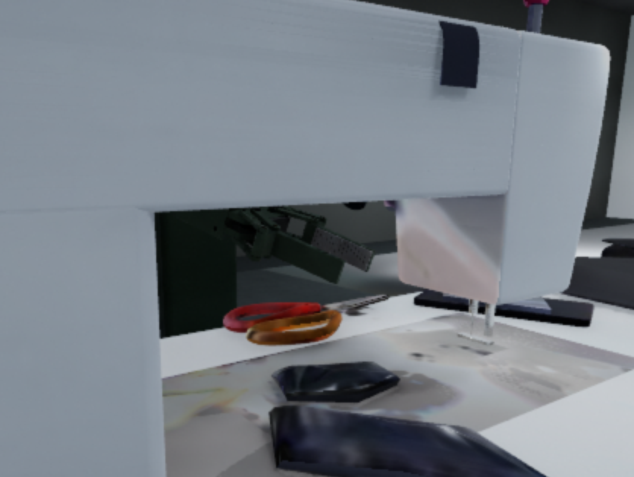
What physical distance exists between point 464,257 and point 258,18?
0.216 m

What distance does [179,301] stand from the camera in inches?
39.42

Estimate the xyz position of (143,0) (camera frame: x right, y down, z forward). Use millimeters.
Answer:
(-66, -90, 210)

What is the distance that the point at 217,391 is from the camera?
368 mm

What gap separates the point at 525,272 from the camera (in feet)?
1.238

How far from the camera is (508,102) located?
0.345 meters

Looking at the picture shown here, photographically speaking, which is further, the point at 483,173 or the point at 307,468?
the point at 483,173

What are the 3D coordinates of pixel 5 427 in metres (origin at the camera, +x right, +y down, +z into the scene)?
(-0.118, 0.072, 0.192)

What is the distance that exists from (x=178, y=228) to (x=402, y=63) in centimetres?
75.7

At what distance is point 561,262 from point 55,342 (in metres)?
0.335

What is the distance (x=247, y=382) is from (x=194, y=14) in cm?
25.2

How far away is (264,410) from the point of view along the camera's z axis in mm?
340

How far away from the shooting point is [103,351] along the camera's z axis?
0.213m

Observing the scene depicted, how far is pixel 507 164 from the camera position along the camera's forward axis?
0.352 m

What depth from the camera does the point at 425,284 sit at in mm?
413

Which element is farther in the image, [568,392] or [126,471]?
[568,392]

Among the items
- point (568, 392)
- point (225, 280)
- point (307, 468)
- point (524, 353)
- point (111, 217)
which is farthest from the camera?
point (225, 280)
